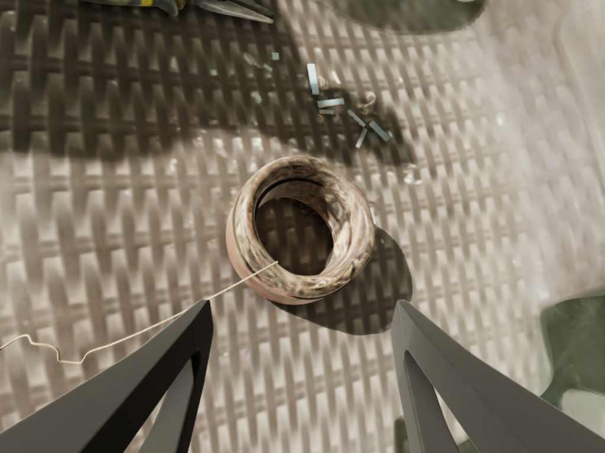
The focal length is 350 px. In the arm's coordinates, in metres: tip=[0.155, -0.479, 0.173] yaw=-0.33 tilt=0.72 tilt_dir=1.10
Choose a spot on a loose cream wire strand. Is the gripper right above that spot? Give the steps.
Loose cream wire strand: at (5, 345)
Spot straight below the gripper: (277, 300)
Gap right in the image ≈ -0.154 m
Gap up in the image ≈ -0.028 m
Image right, in the arm's axes = (cos(yaw), sin(yaw)) = (cos(-0.33), sin(-0.33)) = (0.946, -0.324)
Image up, in the arm's axes = (-sin(yaw), cos(yaw)) = (0.324, 0.946)
Move = gap right × image right + gap up × image up = -0.154 × (0.946, -0.324) + (-0.028) × (0.324, 0.946) = (-0.155, 0.023) m
Goal = tip + move = (0.155, -0.479) + (-0.155, 0.023) = (0.000, -0.456) m
Distance to move = √((-0.155)² + 0.023²) = 0.157 m
Lined up (within 0.02 m)? 0.157 ≥ 0.02, so no
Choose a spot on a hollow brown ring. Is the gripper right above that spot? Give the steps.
Hollow brown ring: at (310, 171)
Spot straight below the gripper: (277, 300)
Gap right in the image ≈ 0.019 m
Gap up in the image ≈ 0.091 m
Image right, in the arm's axes = (cos(yaw), sin(yaw)) = (cos(-0.33), sin(-0.33)) = (0.946, -0.324)
Image up, in the arm's axes = (-sin(yaw), cos(yaw)) = (0.324, 0.946)
Move = gap right × image right + gap up × image up = 0.019 × (0.946, -0.324) + 0.091 × (0.324, 0.946) = (0.047, 0.080) m
Goal = tip + move = (0.155, -0.479) + (0.047, 0.080) = (0.202, -0.399) m
Distance to move = √(0.047² + 0.080²) = 0.093 m
Lined up (within 0.02 m)? 0.093 ≥ 0.02, so no
